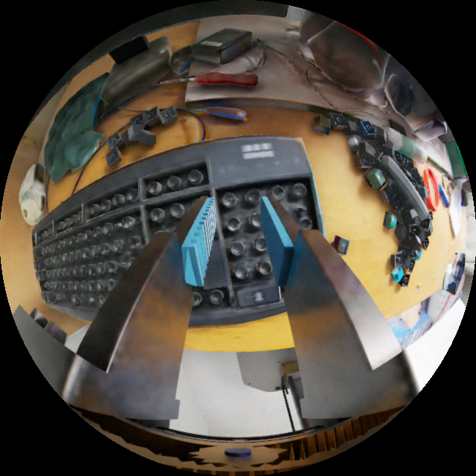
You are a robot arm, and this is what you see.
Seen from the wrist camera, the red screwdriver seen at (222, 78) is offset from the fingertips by 1.5 cm to the left.
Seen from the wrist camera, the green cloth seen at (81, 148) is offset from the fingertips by 20.8 cm to the left.
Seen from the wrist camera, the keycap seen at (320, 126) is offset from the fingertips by 8.4 cm to the right.
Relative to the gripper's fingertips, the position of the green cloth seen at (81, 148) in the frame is higher.
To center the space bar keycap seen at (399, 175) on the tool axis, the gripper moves 17.3 cm to the right and 3.6 cm up.
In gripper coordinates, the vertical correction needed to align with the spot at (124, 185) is 1.2 cm up.
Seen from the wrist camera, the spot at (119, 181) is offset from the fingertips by 10.8 cm to the left.
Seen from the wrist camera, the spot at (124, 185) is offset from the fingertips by 10.4 cm to the left.
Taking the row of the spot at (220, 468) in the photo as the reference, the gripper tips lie above it.
